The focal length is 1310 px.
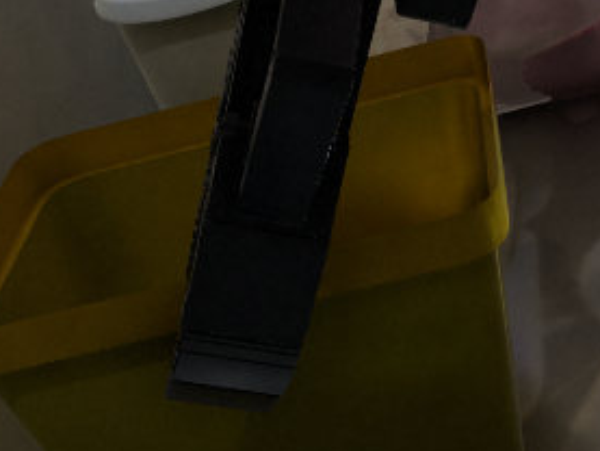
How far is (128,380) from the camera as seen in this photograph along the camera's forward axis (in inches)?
13.73

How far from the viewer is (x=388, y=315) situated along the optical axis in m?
0.33

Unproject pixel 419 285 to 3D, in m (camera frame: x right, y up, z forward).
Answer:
(0.030, -0.015, 0.326)

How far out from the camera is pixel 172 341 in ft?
1.12

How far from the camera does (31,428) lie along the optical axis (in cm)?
36.2

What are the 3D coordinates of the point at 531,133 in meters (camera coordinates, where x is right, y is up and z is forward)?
(0.101, 0.040, 0.568)

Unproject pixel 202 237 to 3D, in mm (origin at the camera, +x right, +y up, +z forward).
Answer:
(-20, -2, 274)

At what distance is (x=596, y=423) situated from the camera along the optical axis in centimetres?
39.5

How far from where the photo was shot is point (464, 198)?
1.395 feet

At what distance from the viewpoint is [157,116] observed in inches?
16.84

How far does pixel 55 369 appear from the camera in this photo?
348mm

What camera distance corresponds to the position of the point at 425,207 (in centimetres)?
42.8
